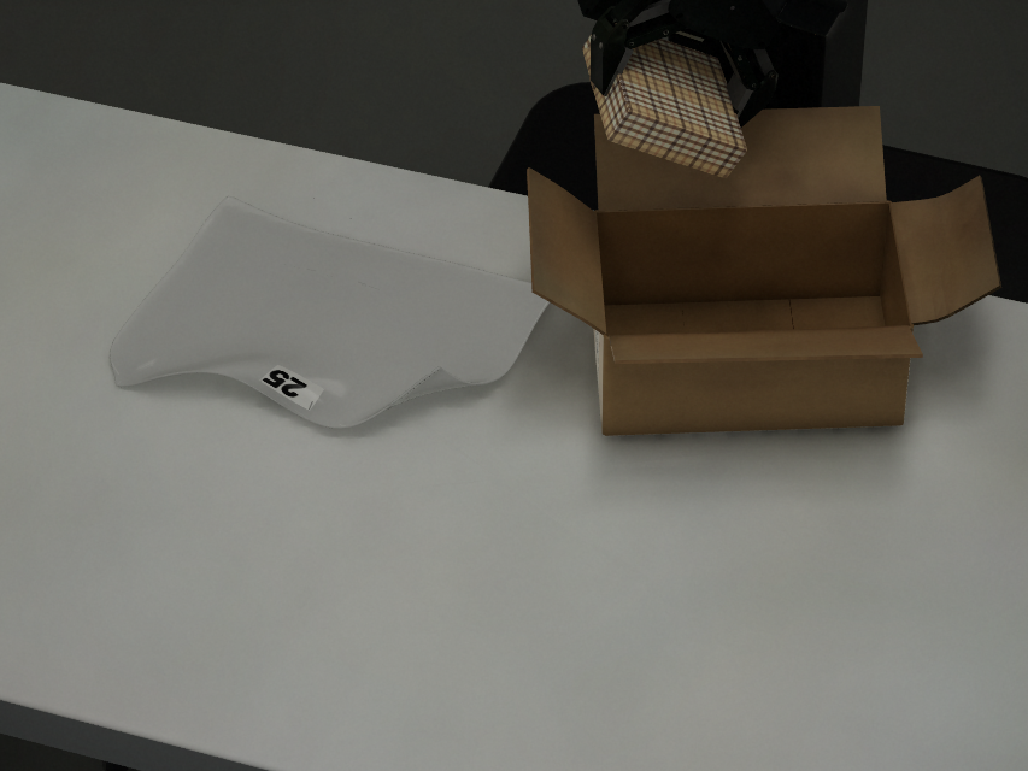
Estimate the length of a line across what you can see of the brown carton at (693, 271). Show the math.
True size ≈ 33.1 cm
Endpoints: (531, 277), (996, 262)
Size in pixels = √((996 − 531)² + (277 − 262)²) = 465 px
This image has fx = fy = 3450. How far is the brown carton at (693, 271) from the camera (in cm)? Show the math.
Distance = focal length × true size ÷ size in pixels = 3450 × 33.1 ÷ 465 = 245.6 cm
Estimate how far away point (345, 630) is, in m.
2.380
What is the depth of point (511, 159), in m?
3.547
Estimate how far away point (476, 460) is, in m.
2.493
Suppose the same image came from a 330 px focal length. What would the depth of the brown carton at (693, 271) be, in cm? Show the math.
Distance = focal length × true size ÷ size in pixels = 330 × 33.1 ÷ 465 = 23.5 cm
